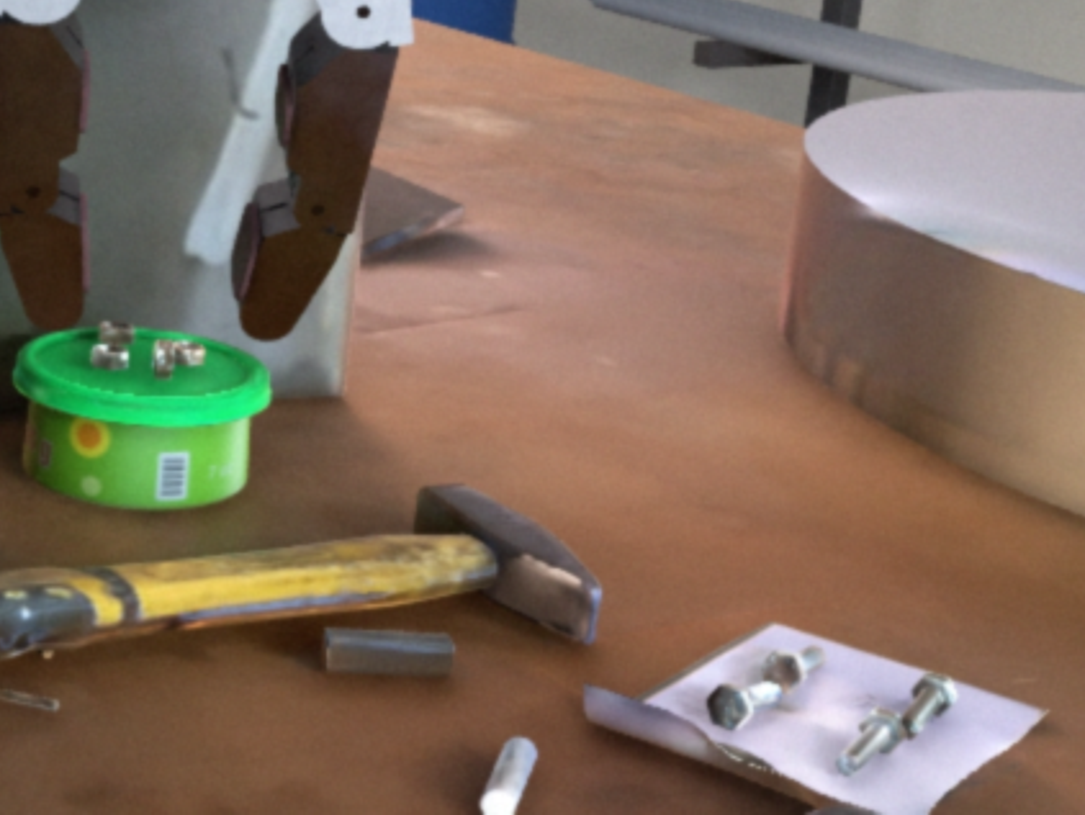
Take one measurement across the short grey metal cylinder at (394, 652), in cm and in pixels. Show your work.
True size ≈ 4.2 cm
Endpoints: (321, 649), (452, 655)
Size in the image = √((452 − 321)² + (655 − 649)²) = 131 px
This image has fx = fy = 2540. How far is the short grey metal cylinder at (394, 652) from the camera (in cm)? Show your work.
Depth = focal length × true size / size in the image = 2540 × 4.2 / 131 = 81.4 cm
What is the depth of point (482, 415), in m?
1.098
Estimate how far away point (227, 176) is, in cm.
104.1
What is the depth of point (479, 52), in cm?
201.5
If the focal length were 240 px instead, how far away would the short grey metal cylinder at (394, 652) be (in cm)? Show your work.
Depth = focal length × true size / size in the image = 240 × 4.2 / 131 = 7.7 cm
